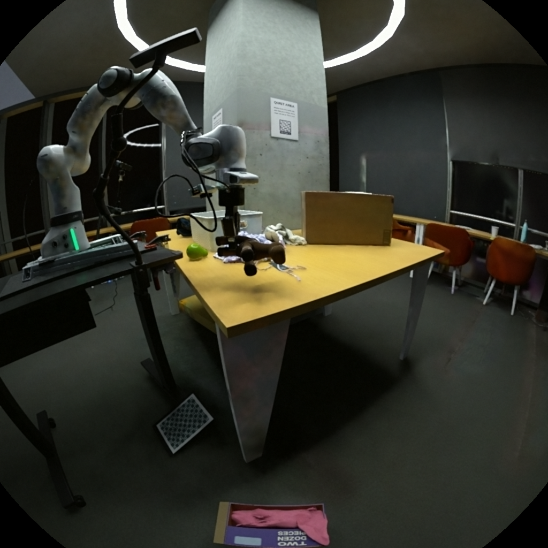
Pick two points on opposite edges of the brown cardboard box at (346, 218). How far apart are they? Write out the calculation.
Actual size ≈ 26.6 cm
Edge pixels: (346, 245), (347, 192)
Size in pixels = sqrt((347 - 346)^2 + (245 - 192)^2) = 53 px
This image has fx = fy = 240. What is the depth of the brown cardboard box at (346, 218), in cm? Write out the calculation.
Depth = focal length * actual size / size in pixels = 240 * 26.6 / 53 = 120.5 cm
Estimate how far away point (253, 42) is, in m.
1.03
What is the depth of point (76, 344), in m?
1.44
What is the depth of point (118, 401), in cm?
101.5
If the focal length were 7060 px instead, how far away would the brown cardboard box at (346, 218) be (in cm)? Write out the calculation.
Depth = focal length * actual size / size in pixels = 7060 * 26.6 / 53 = 3543.3 cm
